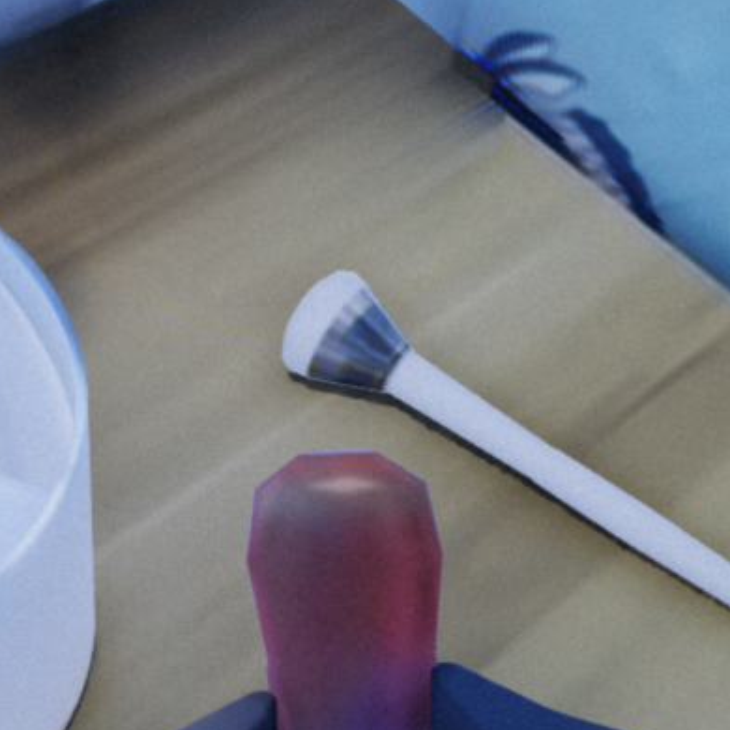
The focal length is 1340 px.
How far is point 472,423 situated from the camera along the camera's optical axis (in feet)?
1.251

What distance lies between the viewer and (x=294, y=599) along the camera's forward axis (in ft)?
0.404

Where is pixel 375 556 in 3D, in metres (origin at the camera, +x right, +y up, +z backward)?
(0.001, -0.017, -0.121)

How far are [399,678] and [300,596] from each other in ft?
0.040

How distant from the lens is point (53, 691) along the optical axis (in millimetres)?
303

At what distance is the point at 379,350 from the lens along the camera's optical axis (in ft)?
1.259

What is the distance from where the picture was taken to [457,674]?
0.391 ft

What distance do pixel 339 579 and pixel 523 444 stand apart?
0.858 feet

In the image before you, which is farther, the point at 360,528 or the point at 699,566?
the point at 699,566

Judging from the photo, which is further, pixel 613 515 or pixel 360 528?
pixel 613 515

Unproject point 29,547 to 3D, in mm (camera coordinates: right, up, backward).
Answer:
(-61, -33, -244)

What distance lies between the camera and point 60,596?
0.907 feet

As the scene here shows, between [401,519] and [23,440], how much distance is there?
0.241 metres

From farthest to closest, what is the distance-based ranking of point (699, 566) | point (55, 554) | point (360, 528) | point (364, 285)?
1. point (364, 285)
2. point (699, 566)
3. point (55, 554)
4. point (360, 528)

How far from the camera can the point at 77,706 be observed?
13.18 inches

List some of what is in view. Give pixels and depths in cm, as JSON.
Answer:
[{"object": "slender reddish purple stick", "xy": [332, 603], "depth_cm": 12.3}, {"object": "large white handled brush", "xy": [356, 347], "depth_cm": 38.2}]

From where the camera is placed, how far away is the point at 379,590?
12.2cm
